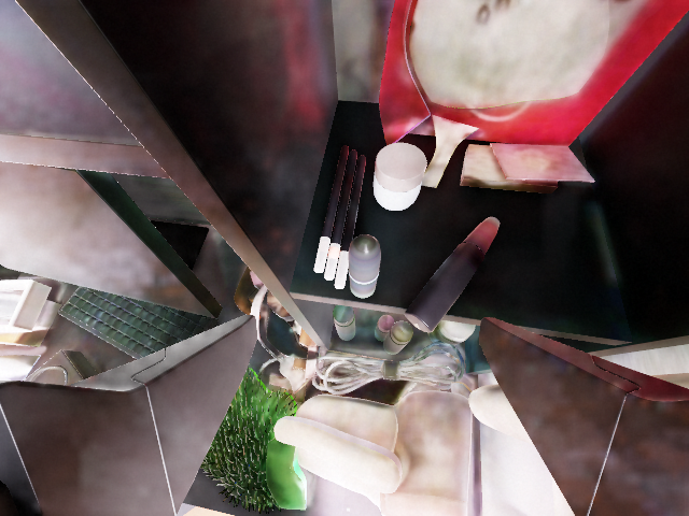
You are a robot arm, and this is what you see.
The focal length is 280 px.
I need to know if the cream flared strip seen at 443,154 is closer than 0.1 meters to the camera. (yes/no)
No.
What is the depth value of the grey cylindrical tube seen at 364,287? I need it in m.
~0.193 meters.
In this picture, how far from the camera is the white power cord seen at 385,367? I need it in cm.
~45.3 centimeters.
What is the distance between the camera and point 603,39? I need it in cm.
~19.4 centimeters.
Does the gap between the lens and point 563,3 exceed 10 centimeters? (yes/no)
Yes.
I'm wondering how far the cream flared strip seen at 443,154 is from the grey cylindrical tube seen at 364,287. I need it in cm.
~14.6 centimeters.
